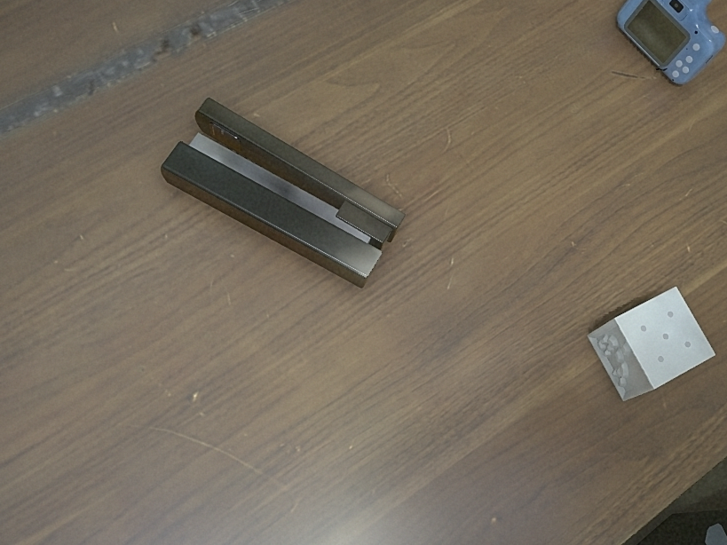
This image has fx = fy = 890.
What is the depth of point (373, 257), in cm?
59.0
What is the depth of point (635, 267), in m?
0.667
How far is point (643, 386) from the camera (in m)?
0.601
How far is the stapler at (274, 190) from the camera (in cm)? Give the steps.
Real size ≈ 14.6 cm
Edges: (191, 141), (381, 254)
Size in the image = √((381 − 191)² + (254 − 141)²) = 221 px
Distance = focal length × real size ÷ size in the image = 890 × 14.6 ÷ 221 = 58.8 cm
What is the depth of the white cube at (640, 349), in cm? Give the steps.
Real size ≈ 7.4 cm
Edges: (605, 369), (695, 319)
Size in the image = √((695 − 605)² + (369 − 319)²) = 103 px
Distance = focal length × real size ÷ size in the image = 890 × 7.4 ÷ 103 = 63.9 cm
